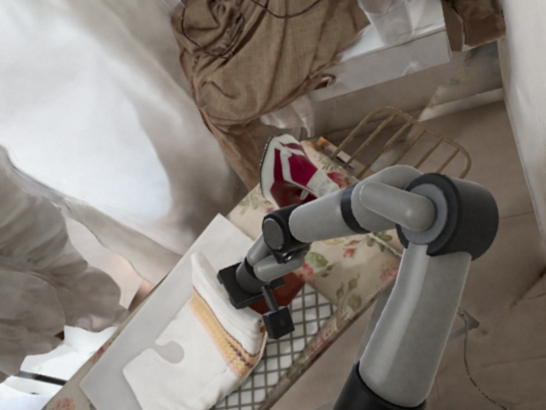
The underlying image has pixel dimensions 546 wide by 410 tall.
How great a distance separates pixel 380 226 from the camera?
0.674m

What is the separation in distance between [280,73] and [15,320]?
0.811 metres

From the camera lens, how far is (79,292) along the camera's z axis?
4.275 feet

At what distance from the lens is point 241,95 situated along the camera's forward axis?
1.460 m

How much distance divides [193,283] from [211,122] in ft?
1.915

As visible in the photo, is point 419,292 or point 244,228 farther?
point 244,228

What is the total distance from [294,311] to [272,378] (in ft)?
0.415

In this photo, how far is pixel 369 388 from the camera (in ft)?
2.022

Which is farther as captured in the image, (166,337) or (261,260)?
(166,337)

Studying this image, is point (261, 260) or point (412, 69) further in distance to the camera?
point (412, 69)

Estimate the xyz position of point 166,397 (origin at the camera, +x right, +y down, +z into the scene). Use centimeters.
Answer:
(-20.1, 36.2, 108.7)

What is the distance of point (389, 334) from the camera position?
1.983 ft

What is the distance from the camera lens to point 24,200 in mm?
1182

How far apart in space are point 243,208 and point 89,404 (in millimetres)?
510

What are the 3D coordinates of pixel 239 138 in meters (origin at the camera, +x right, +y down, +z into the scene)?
(-0.095, -0.187, 1.638)

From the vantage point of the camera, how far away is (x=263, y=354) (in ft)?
3.488

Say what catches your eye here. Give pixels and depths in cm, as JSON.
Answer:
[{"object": "ironing board", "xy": [358, 265], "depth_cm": 106.7}, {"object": "white box", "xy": [396, 67], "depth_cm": 142.5}]

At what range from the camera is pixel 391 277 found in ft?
3.405
